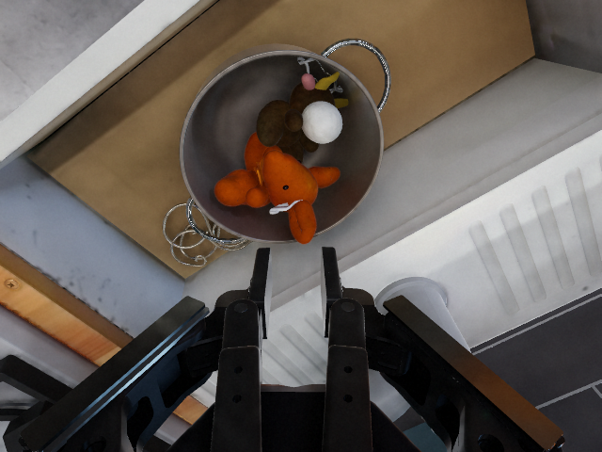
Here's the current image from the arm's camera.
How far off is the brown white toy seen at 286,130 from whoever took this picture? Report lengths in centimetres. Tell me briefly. Roughly 23.5 centimeters.
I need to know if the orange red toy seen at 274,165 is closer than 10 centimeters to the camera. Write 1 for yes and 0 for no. 0
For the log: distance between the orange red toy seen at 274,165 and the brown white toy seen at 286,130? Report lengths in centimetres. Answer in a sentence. It's about 2.7 centimeters.
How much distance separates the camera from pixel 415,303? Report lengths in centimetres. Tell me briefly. Roughly 21.1 centimeters from the viewpoint.
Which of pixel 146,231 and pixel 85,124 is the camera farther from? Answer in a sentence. Pixel 146,231 is deeper.
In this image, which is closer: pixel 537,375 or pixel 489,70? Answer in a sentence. It's pixel 537,375.
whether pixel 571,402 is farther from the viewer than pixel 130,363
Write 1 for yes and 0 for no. 1
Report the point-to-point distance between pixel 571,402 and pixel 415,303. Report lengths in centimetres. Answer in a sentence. It's about 10.4 centimeters.
